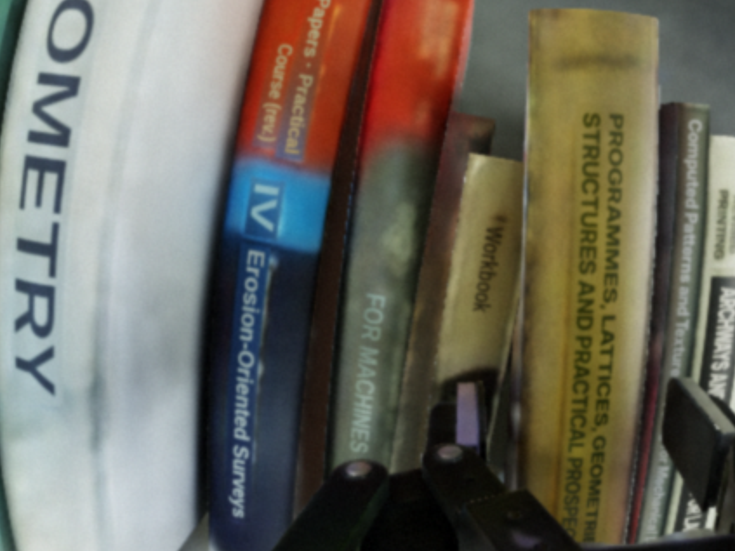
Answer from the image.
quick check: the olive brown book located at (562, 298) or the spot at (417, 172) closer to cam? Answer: olive brown book located at (562, 298)
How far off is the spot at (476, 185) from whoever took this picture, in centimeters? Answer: 16.7
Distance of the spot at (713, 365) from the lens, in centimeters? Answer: 16.5
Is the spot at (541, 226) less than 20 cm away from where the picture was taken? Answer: yes
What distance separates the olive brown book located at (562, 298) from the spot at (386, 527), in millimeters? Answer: 61
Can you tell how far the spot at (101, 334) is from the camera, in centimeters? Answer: 14.1
